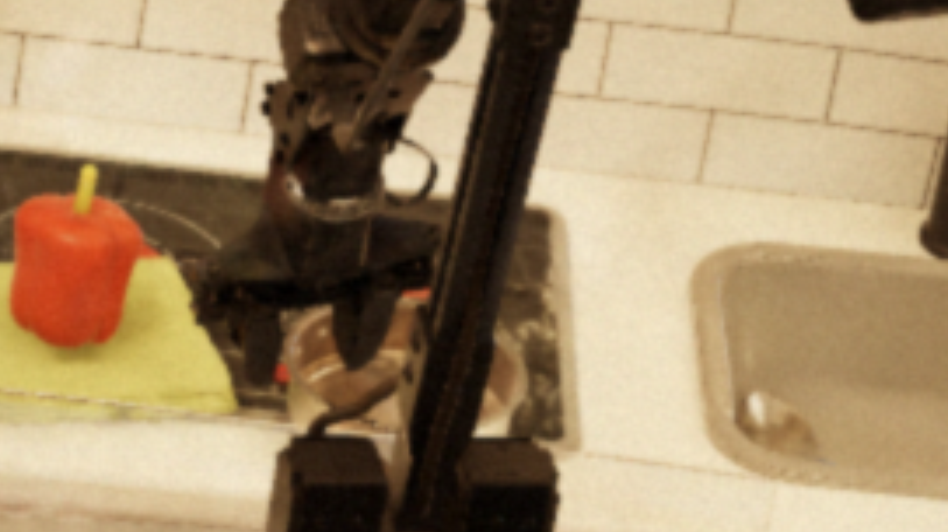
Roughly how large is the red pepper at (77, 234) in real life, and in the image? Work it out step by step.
Physical span ≈ 7.4 cm
Edges: (68, 349), (84, 165)
Span in pixels = sqrt((84 - 68)^2 + (349 - 165)^2) = 185 px
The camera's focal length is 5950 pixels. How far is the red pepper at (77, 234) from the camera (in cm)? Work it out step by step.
Depth = focal length * physical span / span in pixels = 5950 * 7.4 / 185 = 238.0 cm
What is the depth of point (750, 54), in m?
2.54
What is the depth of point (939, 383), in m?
2.55
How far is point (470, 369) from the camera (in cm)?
205.5
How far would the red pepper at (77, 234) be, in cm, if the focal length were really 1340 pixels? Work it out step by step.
Depth = focal length * physical span / span in pixels = 1340 * 7.4 / 185 = 53.6 cm
